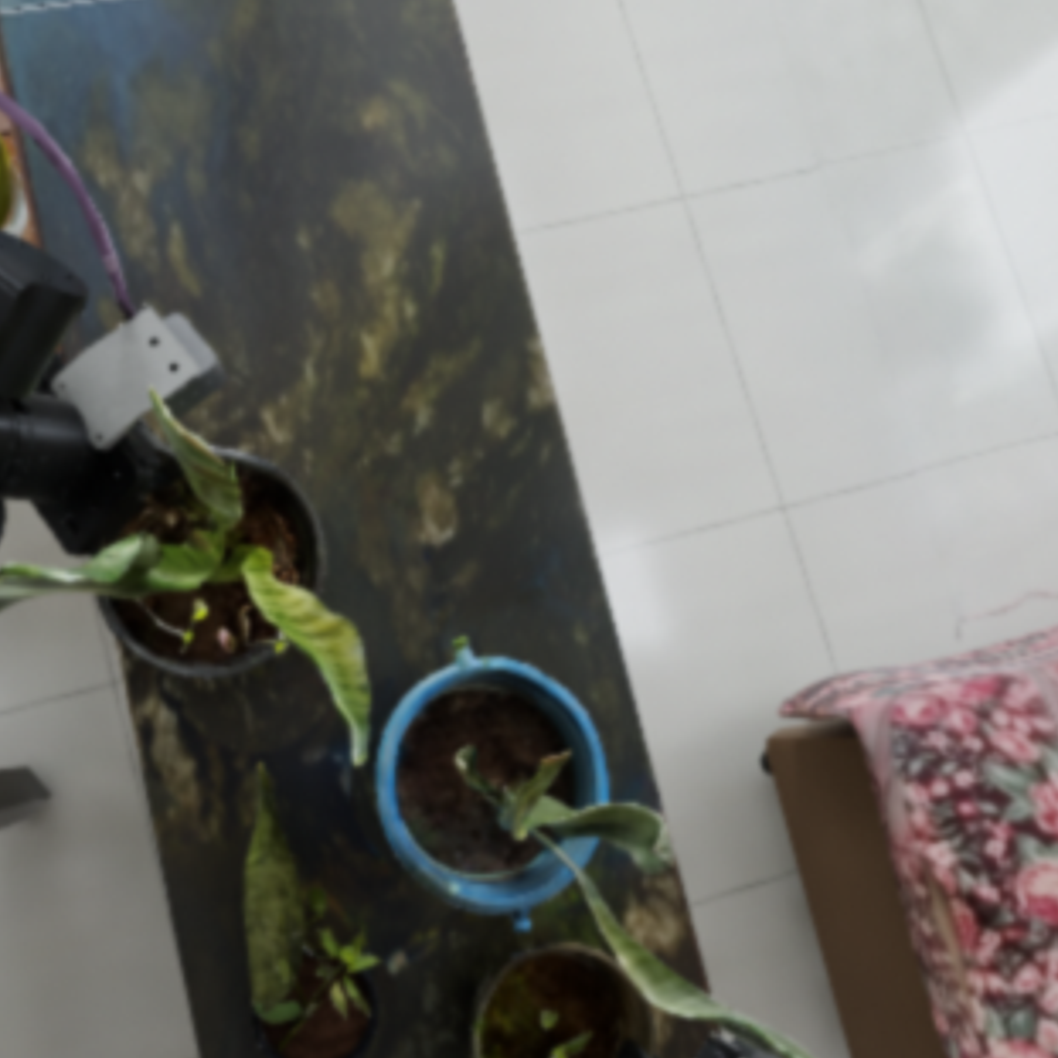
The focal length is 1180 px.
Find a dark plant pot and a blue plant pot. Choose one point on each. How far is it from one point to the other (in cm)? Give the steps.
Dark plant pot: at (250, 539), depth: about 72.3 cm
Blue plant pot: at (454, 743), depth: about 72.4 cm
Gap across the image: about 17.8 cm
Depth gap = 72.4 - 72.3 = 0.1 cm
Distance = sqrt(gap across the image^2 + depth gap^2) = sqrt(17.8^2 + 0.1^2) = 17.8 cm
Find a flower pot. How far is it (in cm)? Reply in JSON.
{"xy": [314, 981], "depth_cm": 73.2}
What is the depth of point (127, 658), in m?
0.796
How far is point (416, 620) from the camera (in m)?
0.822
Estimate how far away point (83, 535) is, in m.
0.628
